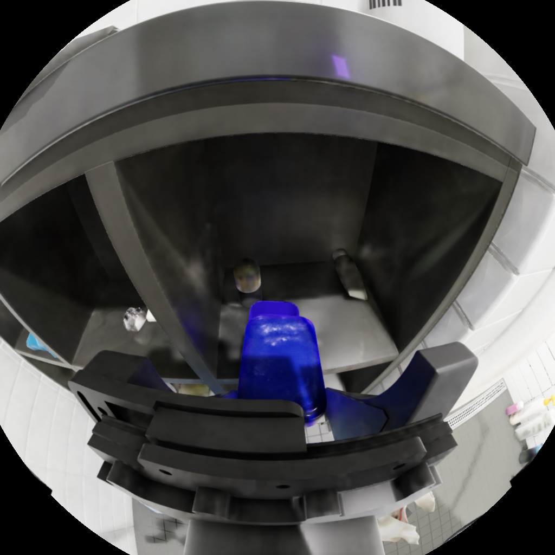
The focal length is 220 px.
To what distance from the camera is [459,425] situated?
1.821 feet

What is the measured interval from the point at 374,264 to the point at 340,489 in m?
0.32

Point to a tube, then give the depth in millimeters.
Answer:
(357, 287), 312 millimeters

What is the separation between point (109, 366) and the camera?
41 millimetres

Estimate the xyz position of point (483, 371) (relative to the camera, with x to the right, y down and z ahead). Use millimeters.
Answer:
(334, 153, 214)

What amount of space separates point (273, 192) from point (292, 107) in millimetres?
229

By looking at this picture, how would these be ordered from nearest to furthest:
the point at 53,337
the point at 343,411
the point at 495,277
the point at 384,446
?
the point at 384,446, the point at 343,411, the point at 495,277, the point at 53,337

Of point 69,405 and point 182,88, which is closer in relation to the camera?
point 182,88

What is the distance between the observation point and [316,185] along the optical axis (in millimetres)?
284

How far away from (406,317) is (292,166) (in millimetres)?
242

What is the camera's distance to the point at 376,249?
0.30 meters

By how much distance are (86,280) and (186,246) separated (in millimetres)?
283

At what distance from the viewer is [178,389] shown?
433mm

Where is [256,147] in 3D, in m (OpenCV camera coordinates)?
(-0.027, -0.165, 0.239)

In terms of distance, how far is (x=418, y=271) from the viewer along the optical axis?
0.20 m

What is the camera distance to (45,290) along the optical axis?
180 mm

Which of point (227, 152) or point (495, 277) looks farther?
point (227, 152)

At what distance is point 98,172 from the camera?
67 millimetres
